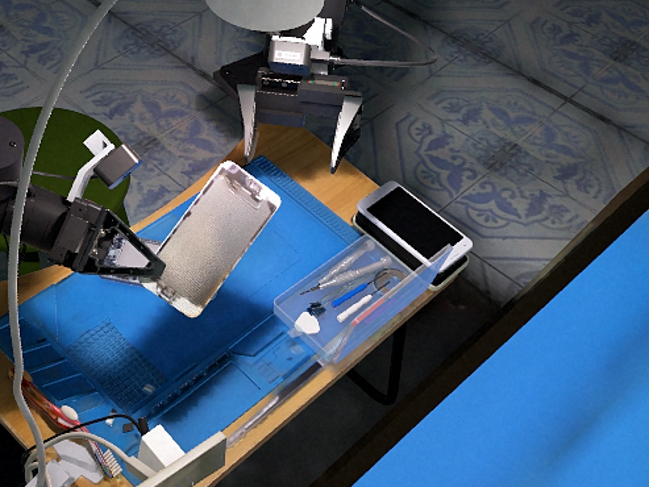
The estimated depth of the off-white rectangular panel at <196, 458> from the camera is 80.7 cm.
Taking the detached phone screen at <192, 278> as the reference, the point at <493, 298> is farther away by 80.9 cm.
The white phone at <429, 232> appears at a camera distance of 111.6 cm.
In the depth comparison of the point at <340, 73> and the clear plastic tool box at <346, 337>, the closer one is the clear plastic tool box at <346, 337>.
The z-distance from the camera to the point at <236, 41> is 213.2 cm.
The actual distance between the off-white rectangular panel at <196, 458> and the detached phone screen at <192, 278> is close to 17.4 cm.
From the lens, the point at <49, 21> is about 212.9 cm away.
